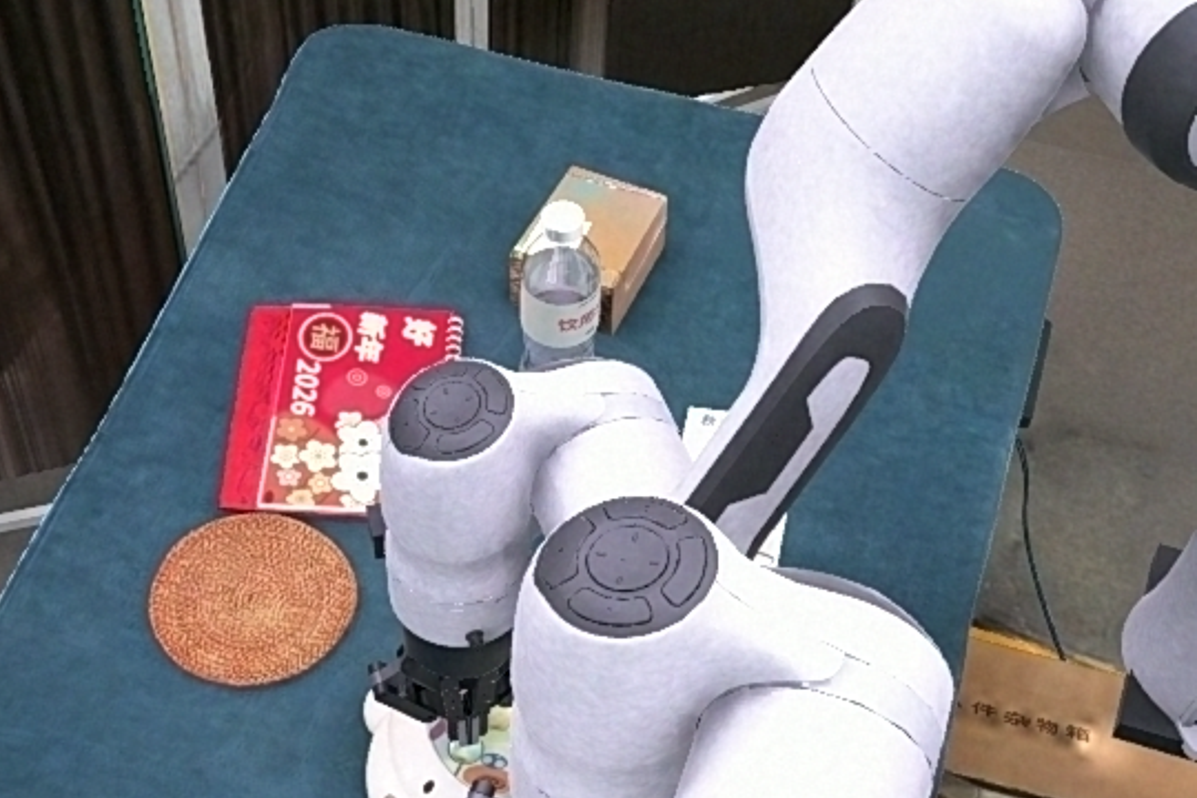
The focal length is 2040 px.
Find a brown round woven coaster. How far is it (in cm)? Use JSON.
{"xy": [251, 588], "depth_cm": 155.4}
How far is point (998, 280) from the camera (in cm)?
173.4
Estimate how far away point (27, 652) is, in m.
1.527
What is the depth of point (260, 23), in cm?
203.4
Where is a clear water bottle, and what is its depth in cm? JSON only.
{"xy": [548, 309], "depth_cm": 151.4}
